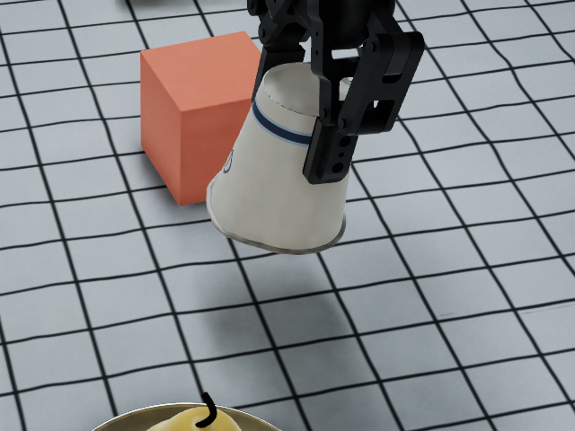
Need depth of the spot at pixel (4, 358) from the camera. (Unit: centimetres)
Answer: 86.8
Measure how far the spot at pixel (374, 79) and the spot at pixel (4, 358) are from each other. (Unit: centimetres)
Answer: 25.6
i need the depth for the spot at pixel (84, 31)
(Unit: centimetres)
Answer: 110.9
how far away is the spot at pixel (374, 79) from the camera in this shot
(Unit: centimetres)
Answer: 76.4
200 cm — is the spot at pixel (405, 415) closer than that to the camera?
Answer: yes
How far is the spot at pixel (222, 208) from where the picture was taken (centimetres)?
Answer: 86.3
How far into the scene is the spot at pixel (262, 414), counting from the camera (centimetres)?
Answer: 85.0
